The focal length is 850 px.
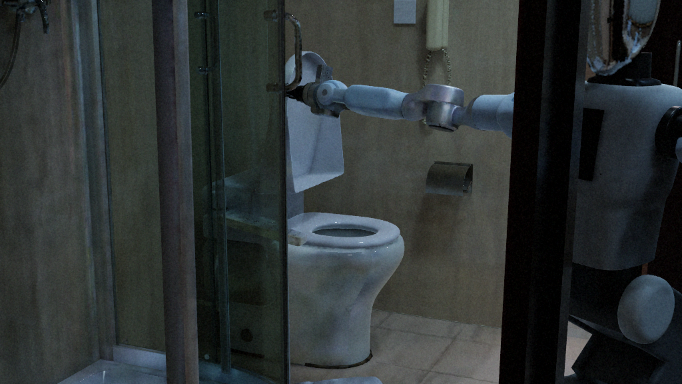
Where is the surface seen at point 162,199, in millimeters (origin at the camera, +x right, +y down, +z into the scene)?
(-277, 12, 1318)

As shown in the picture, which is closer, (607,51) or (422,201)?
(607,51)

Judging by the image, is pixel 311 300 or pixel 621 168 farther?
pixel 311 300

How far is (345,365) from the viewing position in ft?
9.411

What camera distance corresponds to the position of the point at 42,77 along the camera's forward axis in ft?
7.406

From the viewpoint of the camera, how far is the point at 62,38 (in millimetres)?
2312

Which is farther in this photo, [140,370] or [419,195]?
[419,195]

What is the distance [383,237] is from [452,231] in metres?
0.554

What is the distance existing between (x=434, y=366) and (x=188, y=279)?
1.707m

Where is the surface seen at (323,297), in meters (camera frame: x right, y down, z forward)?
(-0.058, 0.345, 2.771)

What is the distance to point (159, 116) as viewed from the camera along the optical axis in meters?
1.290

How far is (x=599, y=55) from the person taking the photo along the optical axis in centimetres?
168.4

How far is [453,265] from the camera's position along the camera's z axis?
3.257 metres

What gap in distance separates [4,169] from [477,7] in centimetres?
171.5

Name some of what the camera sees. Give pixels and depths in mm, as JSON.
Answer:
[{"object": "toilet seat", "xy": [384, 230], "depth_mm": 2845}, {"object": "glass shower door", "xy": [299, 50], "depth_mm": 1664}]

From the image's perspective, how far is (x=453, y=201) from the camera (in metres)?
3.207

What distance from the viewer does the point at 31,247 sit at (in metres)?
2.274

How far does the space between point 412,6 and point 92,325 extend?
1.586m
